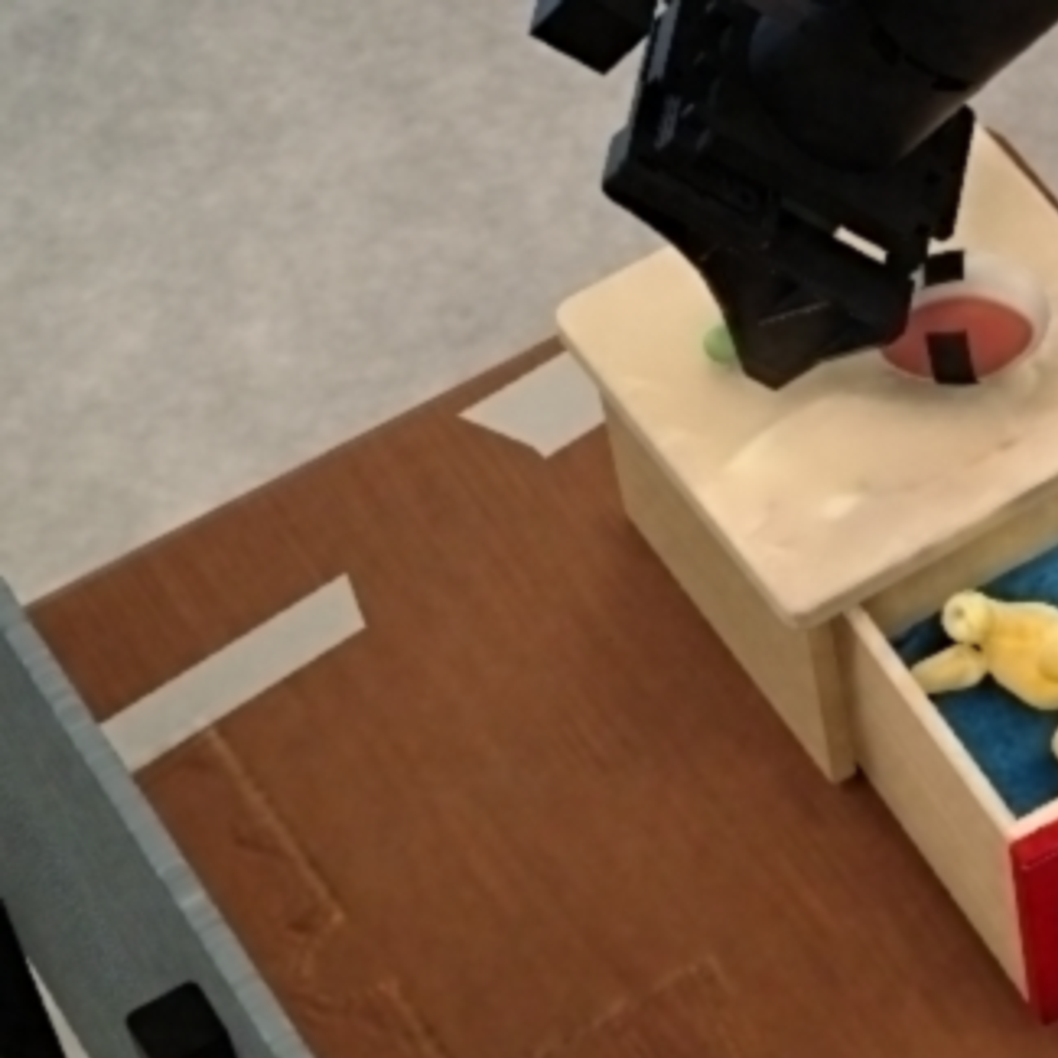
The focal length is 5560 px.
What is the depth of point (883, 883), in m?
1.713
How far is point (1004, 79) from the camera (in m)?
2.798
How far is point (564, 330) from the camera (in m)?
1.720
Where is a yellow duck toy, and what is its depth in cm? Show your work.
Location: (1014, 652)
Opposite edges: (1006, 690), (1018, 602)
Apparent span = √((1018 − 1006)² + (690 − 602)²) = 89 px
Real span ≈ 2.7 cm
Distance from the camera = focal length × real span ÷ apparent span = 5560 × 2.7 ÷ 89 = 168.7 cm
